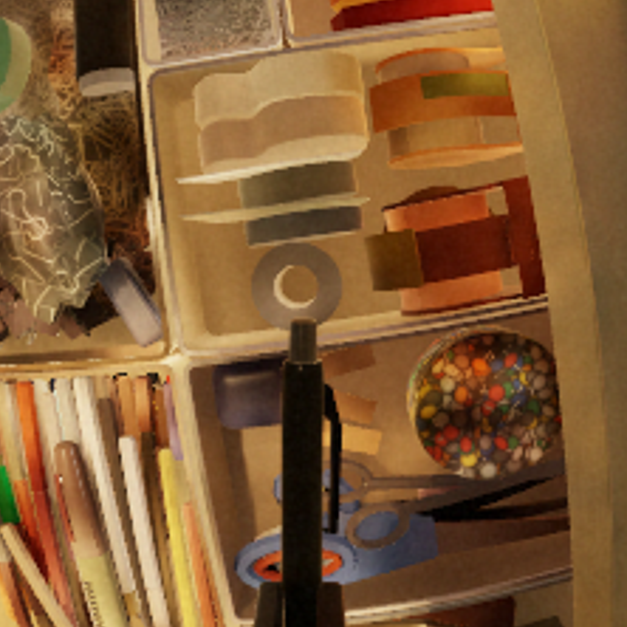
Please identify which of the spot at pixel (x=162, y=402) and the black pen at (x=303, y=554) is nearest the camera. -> black pen at (x=303, y=554)
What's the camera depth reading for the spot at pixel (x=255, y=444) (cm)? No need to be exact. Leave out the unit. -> 38
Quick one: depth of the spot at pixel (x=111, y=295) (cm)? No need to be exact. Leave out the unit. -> 33
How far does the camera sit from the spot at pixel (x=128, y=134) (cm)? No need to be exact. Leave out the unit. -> 33
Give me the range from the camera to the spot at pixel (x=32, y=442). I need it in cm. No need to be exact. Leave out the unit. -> 33
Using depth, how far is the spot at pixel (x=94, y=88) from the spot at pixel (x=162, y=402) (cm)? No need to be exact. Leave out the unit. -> 17
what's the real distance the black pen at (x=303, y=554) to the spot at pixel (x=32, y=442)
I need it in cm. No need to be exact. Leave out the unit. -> 24
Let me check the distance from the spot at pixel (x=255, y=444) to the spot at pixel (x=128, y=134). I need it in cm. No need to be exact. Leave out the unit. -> 19
